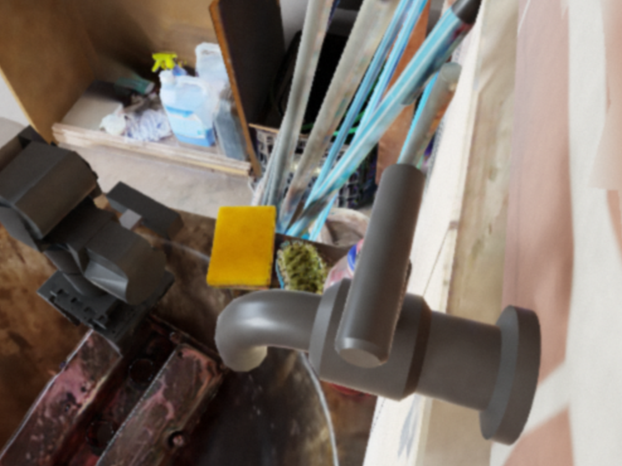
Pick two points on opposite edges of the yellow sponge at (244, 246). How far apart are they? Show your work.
Physical size ≈ 7.5 cm
Edge pixels: (213, 244), (274, 249)
Size in the image = sqrt((274 - 213)^2 + (249 - 244)^2) = 61 px
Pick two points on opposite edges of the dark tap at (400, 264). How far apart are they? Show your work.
Physical size ≈ 5.4 cm
Edge pixels: (366, 392), (425, 177)
Size in the image = sqrt((425 - 366)^2 + (392 - 177)^2) = 223 px
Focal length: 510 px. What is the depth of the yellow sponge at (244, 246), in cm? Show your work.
Depth = focal length * physical size / size in the image = 510 * 7.5 / 61 = 62.7 cm
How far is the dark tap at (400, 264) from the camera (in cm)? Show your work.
Depth = focal length * physical size / size in the image = 510 * 5.4 / 223 = 12.3 cm
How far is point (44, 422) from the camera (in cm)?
59.3
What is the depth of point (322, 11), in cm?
46.0
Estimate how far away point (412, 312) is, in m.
0.123
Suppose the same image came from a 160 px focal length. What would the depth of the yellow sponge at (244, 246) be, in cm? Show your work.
Depth = focal length * physical size / size in the image = 160 * 7.5 / 61 = 19.7 cm
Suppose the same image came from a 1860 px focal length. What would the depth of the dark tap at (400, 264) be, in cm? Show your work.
Depth = focal length * physical size / size in the image = 1860 * 5.4 / 223 = 45.0 cm
